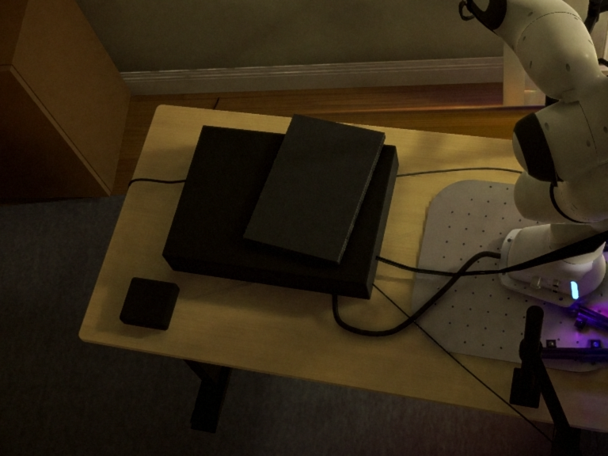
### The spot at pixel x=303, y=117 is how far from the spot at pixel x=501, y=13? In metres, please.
0.80

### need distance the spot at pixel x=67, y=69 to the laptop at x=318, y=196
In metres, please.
1.27

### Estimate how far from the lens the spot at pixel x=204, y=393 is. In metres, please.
2.87

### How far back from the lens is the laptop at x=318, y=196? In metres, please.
2.11

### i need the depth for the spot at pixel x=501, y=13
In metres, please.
1.47

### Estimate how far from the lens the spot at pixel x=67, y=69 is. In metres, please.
3.00

